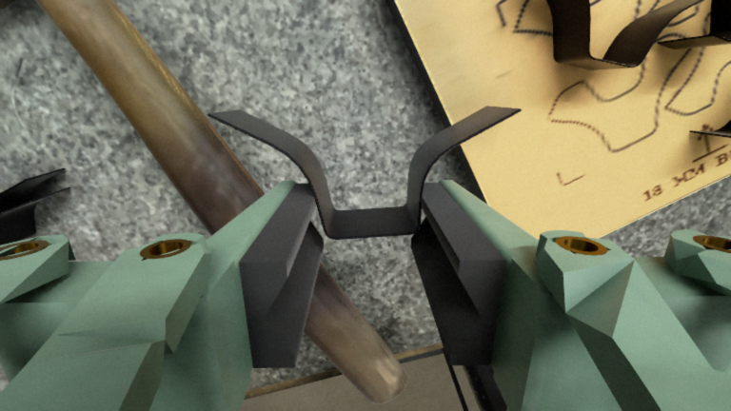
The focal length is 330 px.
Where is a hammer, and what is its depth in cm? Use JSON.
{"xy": [193, 166], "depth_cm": 15.0}
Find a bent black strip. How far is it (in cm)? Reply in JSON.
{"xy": [431, 150], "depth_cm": 9.1}
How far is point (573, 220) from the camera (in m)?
0.17
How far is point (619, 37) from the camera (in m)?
0.14
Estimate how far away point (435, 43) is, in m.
0.14
